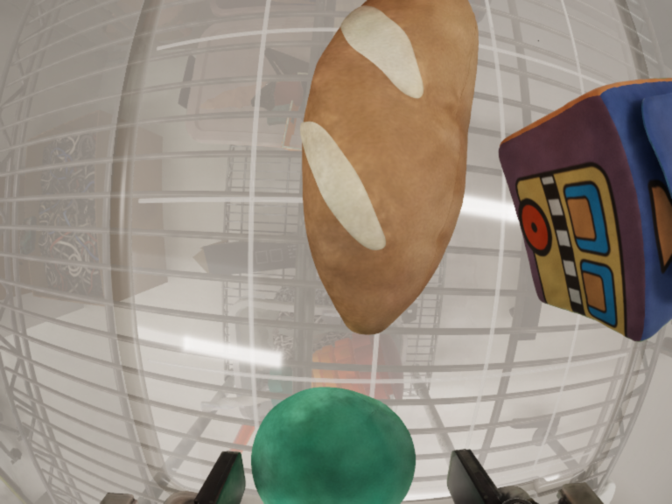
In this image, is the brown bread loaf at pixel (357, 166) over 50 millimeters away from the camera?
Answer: yes
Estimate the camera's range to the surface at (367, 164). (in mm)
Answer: 85 millimeters
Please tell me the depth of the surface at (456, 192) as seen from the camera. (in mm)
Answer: 99 millimeters
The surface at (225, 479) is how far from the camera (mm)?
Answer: 88 millimeters
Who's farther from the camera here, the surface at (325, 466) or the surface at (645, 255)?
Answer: the surface at (325, 466)
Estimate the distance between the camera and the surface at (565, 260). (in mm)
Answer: 103 millimeters
